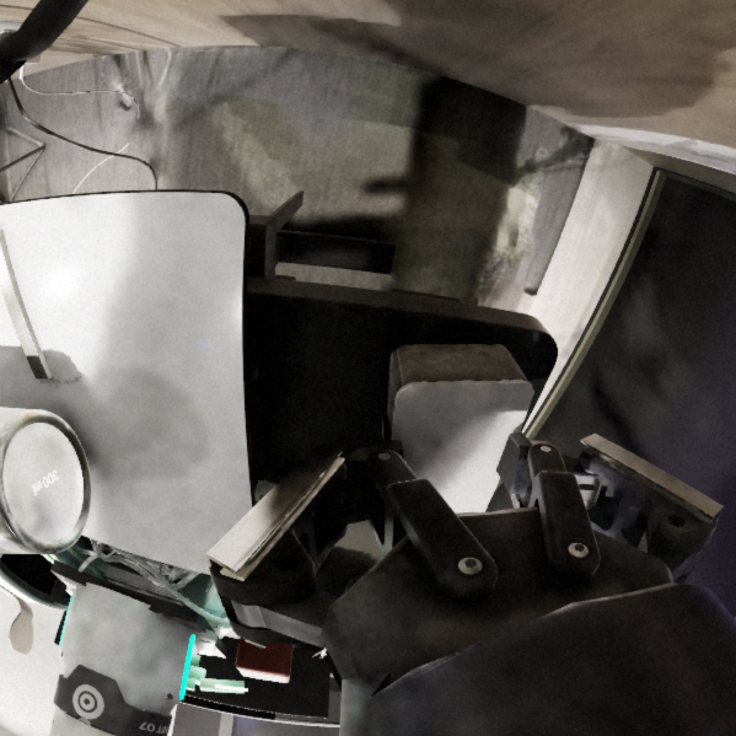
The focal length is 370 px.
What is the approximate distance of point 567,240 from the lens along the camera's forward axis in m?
0.83

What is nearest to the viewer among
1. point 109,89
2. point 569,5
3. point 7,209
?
point 7,209

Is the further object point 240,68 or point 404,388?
point 240,68

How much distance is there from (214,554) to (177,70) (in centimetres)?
98.8

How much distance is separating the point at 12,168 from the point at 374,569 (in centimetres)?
141.0

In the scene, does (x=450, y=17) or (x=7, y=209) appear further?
(x=450, y=17)

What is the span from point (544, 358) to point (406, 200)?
74.3 cm

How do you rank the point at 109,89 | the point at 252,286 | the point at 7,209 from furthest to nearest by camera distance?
1. the point at 109,89
2. the point at 252,286
3. the point at 7,209

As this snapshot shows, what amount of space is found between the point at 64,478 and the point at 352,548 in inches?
8.49

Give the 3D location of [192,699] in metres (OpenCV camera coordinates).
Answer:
(-0.269, 0.513, 0.360)

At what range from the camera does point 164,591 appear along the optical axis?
31.4cm

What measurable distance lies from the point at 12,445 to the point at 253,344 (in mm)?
111

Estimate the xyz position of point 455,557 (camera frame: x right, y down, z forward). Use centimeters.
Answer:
(1.8, 3.9, 6.9)

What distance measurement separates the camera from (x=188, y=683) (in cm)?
24.8

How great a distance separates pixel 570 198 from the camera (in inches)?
30.31

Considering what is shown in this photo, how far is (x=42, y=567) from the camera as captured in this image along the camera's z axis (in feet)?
1.08

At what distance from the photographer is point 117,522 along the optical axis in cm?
15.7

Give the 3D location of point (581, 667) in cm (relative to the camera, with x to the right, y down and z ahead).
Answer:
(2.4, 3.3, 2.6)

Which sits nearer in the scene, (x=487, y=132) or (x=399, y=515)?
(x=399, y=515)

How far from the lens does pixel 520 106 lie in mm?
648

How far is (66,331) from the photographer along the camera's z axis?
0.314 ft

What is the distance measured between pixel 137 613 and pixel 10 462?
0.27 meters

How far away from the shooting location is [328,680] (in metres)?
0.43
